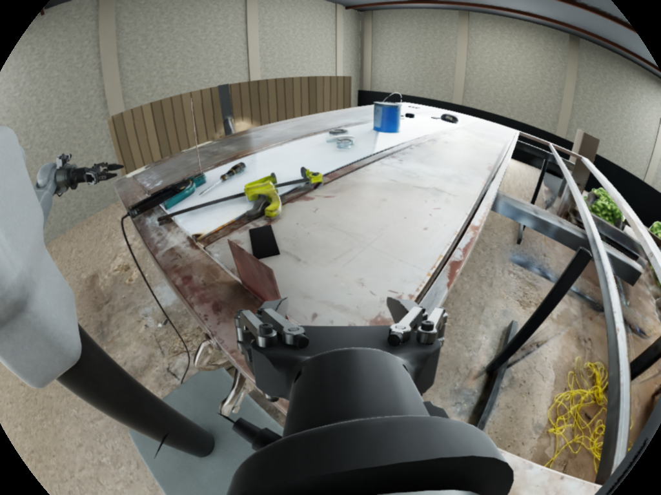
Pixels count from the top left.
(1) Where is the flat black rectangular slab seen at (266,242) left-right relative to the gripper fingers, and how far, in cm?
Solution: Should be 13.3 centimeters to the left.
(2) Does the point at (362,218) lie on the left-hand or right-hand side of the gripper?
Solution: Right!
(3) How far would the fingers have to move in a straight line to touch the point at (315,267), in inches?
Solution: Roughly 9.2 inches.
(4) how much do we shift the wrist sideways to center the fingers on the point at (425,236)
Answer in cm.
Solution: About 20.6 centimeters to the right, I think.
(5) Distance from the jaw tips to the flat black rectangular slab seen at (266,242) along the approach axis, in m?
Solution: 0.294 meters along the approach axis.
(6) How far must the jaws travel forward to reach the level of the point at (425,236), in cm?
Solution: Looks like 31.2 centimeters.
